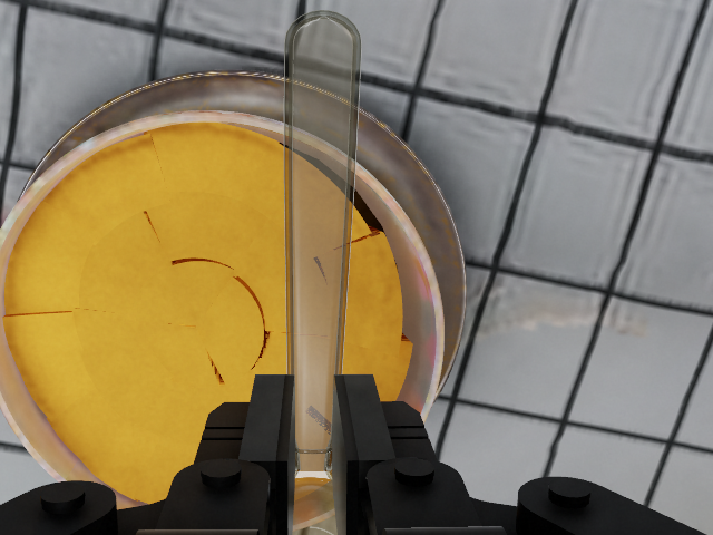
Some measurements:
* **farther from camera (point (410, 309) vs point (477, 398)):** point (477, 398)
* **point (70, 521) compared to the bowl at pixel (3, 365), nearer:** point (70, 521)
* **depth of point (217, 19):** 25.8 cm
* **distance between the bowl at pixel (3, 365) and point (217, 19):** 11.2 cm
